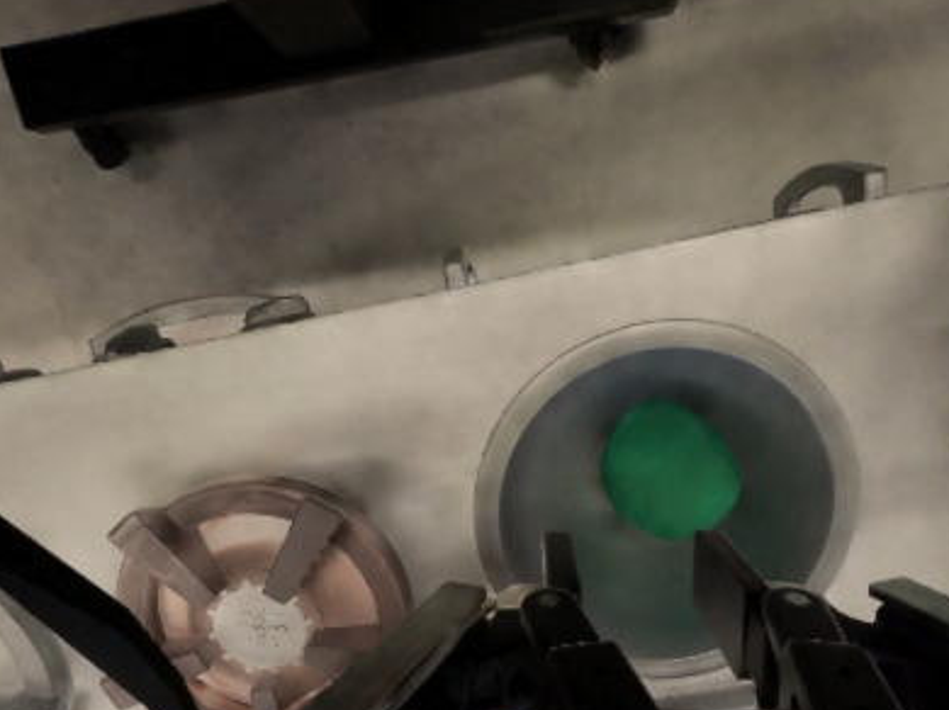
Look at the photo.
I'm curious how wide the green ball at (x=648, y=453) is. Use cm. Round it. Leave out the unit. 6
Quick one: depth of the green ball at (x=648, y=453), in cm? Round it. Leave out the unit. 26
